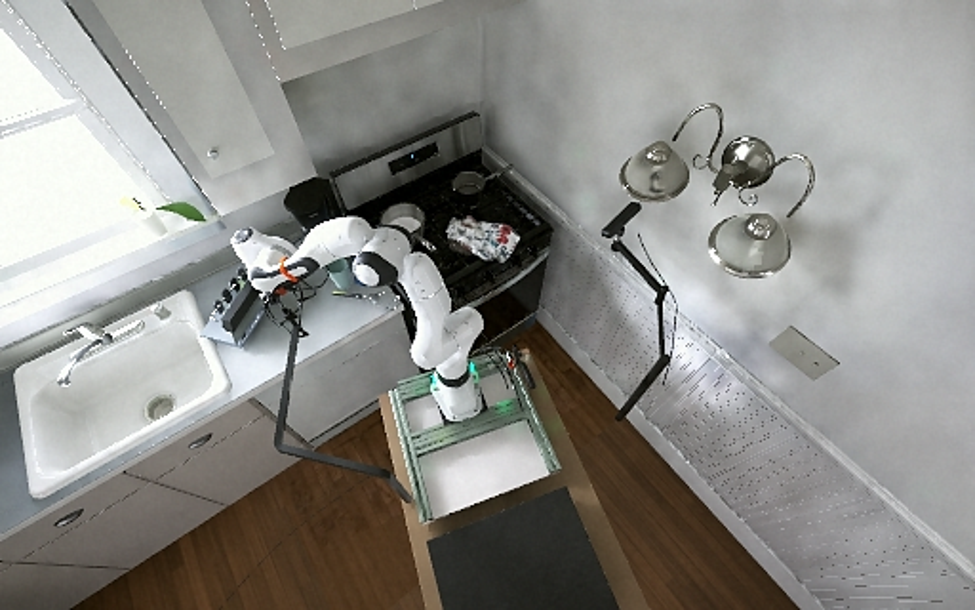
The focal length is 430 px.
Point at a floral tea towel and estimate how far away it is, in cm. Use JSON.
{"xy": [480, 239], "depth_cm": 182.9}
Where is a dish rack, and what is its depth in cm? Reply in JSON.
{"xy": [233, 325], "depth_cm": 155.2}
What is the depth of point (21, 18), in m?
1.037
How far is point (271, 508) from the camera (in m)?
2.148
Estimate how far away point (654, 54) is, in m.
1.243
